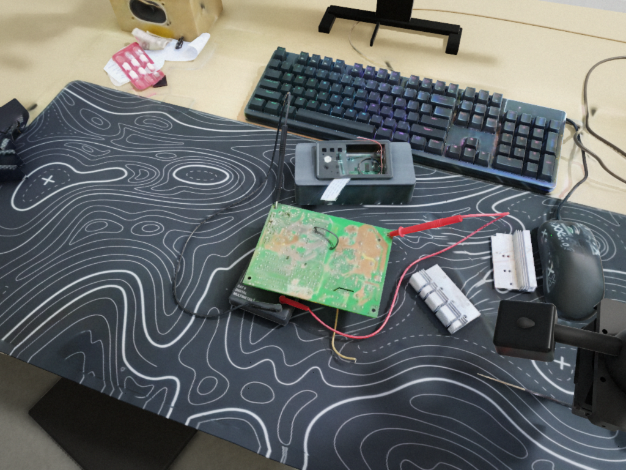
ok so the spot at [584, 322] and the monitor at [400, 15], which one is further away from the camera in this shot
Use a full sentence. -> Of the spot at [584, 322] and the monitor at [400, 15], the camera is farther from the monitor at [400, 15].
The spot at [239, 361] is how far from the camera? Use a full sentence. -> The z-distance from the camera to the spot at [239, 361] is 49.2 cm.
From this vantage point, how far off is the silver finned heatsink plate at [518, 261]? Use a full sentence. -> From where the picture was taken, the silver finned heatsink plate at [518, 261] is about 53.9 cm away.
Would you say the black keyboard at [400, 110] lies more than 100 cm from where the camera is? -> no
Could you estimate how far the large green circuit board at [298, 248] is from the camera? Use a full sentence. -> The range from the camera to the large green circuit board at [298, 248] is 50.9 cm.
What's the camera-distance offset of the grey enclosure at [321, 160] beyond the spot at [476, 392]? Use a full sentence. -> Behind the spot at [476, 392], at a greater camera distance, sits the grey enclosure at [321, 160], by 10.6 cm.
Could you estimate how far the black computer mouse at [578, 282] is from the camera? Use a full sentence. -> The estimated depth of the black computer mouse at [578, 282] from the camera is 50.5 cm.
